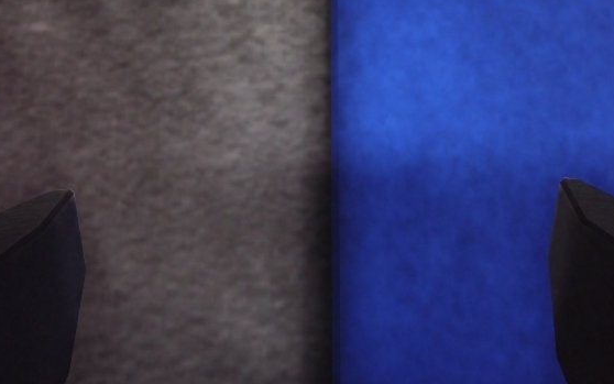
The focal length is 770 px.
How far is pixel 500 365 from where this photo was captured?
0.11 meters

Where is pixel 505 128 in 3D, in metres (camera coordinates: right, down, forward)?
(0.032, -0.010, 0.124)

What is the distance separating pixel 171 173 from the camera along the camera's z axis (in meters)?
0.13

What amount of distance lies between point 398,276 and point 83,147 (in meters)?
0.06

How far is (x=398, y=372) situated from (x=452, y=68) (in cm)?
5.0

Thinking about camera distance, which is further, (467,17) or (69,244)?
(467,17)

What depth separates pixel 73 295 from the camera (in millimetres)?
86

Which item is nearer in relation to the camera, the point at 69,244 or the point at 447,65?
the point at 69,244

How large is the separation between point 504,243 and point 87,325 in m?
0.07

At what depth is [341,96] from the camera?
127 millimetres

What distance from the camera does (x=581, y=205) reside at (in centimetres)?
7.9

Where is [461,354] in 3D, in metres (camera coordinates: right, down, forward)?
(0.023, 0.024, 0.114)

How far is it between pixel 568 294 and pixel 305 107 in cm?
6.4

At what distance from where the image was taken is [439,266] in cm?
11.8

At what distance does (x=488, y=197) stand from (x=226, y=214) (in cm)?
4.2

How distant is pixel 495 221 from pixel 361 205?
0.02 meters

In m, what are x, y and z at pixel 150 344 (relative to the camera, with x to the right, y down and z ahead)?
(-0.024, 0.024, 0.121)

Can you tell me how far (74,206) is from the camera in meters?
0.09

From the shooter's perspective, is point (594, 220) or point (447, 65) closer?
point (594, 220)

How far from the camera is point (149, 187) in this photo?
0.13 metres

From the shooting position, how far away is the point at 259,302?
122 mm
